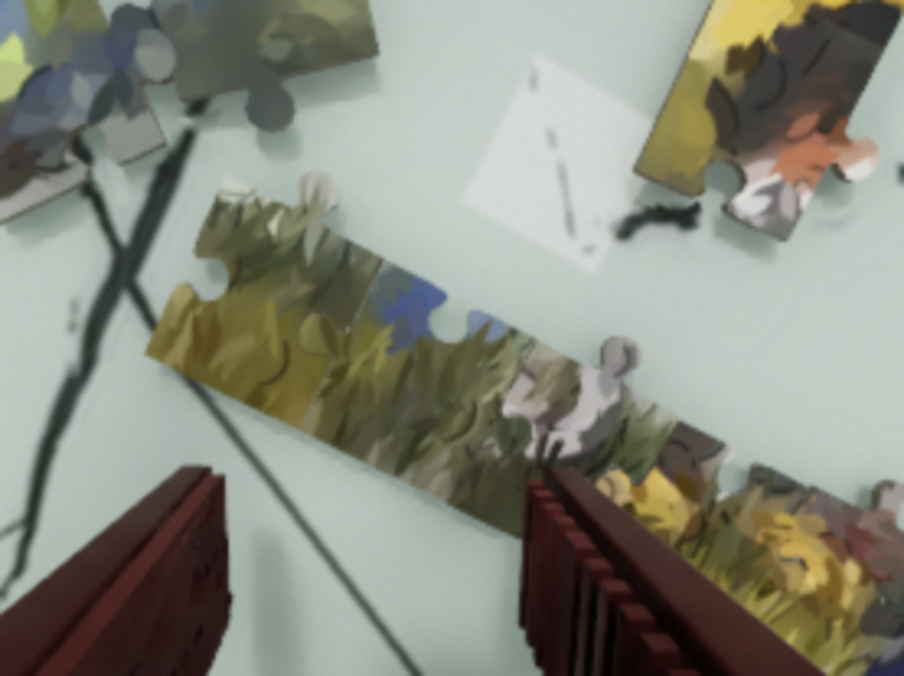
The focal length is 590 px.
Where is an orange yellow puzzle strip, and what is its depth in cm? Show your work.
Position in the image: (719, 99)
Edge pixels: (704, 16), (864, 90)
Apparent span = sqrt((864 - 704)^2 + (90 - 16)^2) = 176 px
True span ≈ 2.8 cm
Depth = focal length * true span / apparent span = 590 * 2.8 / 176 = 9.4 cm
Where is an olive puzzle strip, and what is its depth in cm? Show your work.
Position in the image: (314, 279)
Edge pixels: (195, 245), (505, 396)
Apparent span = sqrt((505 - 195)^2 + (396 - 245)^2) = 345 px
True span ≈ 5.5 cm
Depth = focal length * true span / apparent span = 590 * 5.5 / 345 = 9.4 cm
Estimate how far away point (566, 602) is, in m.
0.06
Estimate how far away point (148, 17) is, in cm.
8.8
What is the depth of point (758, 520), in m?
0.10
